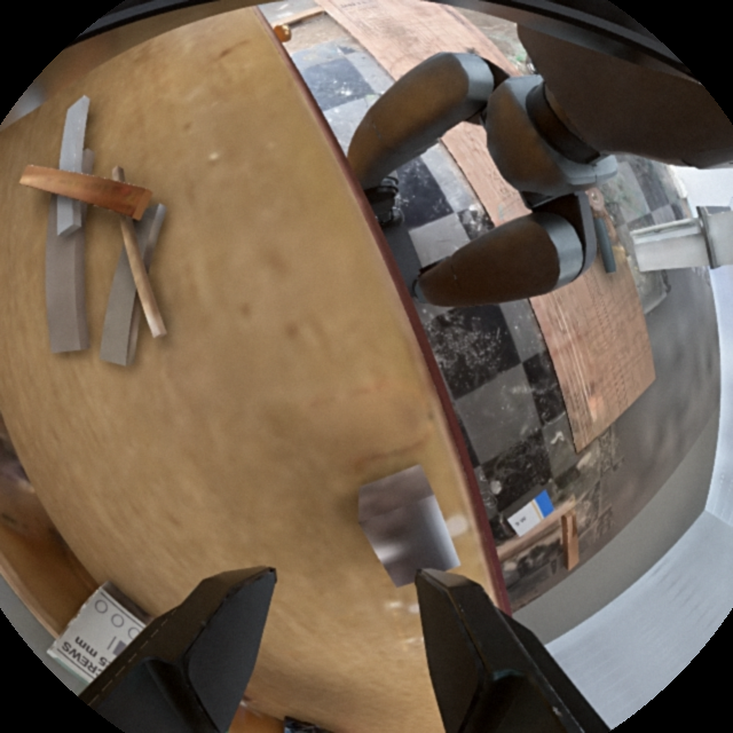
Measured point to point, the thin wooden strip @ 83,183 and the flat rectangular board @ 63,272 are 2.3 inches apart.
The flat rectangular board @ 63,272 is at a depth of 4.6 inches.
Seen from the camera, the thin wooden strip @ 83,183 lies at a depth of 3.7 inches.
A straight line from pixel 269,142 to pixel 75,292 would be 5.8 inches long.
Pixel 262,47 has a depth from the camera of 4.3 inches.
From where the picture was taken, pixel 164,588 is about 6.6 inches away.
